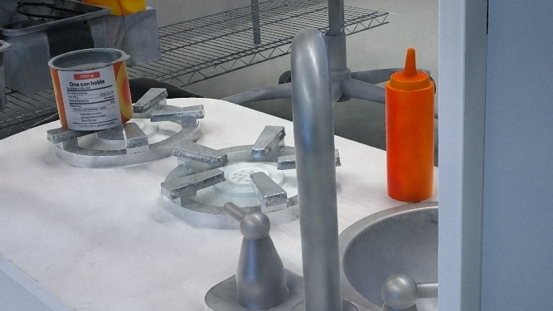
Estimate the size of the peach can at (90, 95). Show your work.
Physical span: about 6.2 cm
Endpoints: (56, 101), (129, 90)
Span in pixels = sqrt((129 - 56)^2 + (101 - 90)^2) = 74 px
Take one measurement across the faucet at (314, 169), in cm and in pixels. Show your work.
Physical span: about 1.9 cm
Endpoints: (296, 171), (335, 168)
Span in pixels = sqrt((335 - 296)^2 + (171 - 168)^2) = 39 px
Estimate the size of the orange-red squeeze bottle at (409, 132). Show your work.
Physical span: about 9.4 cm
Endpoints: (409, 77), (409, 202)
Span in pixels = 202 - 77 = 125 px
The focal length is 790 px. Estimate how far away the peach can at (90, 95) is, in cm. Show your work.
Depth = focal length * physical span / span in pixels = 790 * 6.2 / 74 = 66.2 cm
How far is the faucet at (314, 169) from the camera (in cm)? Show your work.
Depth = focal length * physical span / span in pixels = 790 * 1.9 / 39 = 38.5 cm
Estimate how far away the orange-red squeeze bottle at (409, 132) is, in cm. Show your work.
Depth = focal length * physical span / span in pixels = 790 * 9.4 / 125 = 59.4 cm
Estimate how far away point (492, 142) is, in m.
0.230
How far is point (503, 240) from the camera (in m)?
0.238
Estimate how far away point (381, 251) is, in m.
0.555
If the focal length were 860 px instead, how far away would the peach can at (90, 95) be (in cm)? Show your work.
Depth = focal length * physical span / span in pixels = 860 * 6.2 / 74 = 72.1 cm
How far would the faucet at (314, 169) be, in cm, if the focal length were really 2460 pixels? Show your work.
Depth = focal length * physical span / span in pixels = 2460 * 1.9 / 39 = 119.8 cm
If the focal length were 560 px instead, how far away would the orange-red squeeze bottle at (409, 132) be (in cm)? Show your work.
Depth = focal length * physical span / span in pixels = 560 * 9.4 / 125 = 42.1 cm
